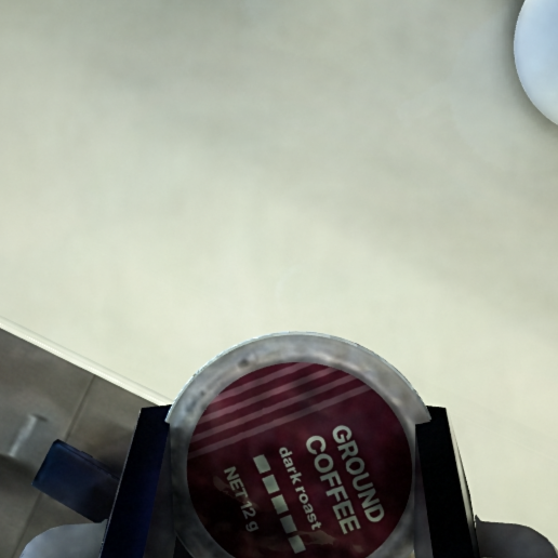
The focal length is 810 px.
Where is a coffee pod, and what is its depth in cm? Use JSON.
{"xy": [313, 523], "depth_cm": 14.6}
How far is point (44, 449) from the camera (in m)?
1.250
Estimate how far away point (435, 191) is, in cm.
34.8
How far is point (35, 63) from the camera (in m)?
0.340
